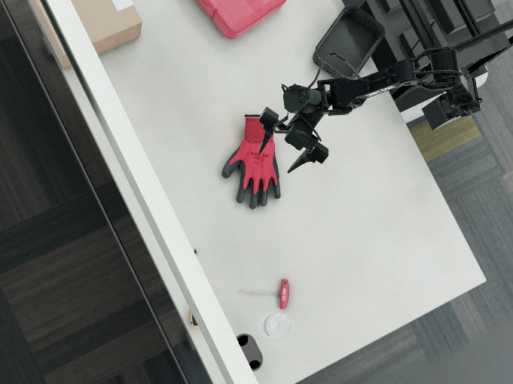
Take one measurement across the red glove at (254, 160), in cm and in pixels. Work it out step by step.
Real size ≈ 13.9 cm
Endpoints: (224, 165), (275, 158)
Size in the image = √((275 - 224)² + (165 - 158)²) = 51 px
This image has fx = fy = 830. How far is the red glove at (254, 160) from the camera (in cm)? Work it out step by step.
Distance = focal length · real size / size in the image = 830 · 13.9 / 51 = 226.2 cm
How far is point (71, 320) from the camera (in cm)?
279.6
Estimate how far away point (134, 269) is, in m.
2.768
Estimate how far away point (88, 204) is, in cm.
287.6
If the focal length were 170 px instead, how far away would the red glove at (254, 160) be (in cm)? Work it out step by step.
Distance = focal length · real size / size in the image = 170 · 13.9 / 51 = 46.3 cm
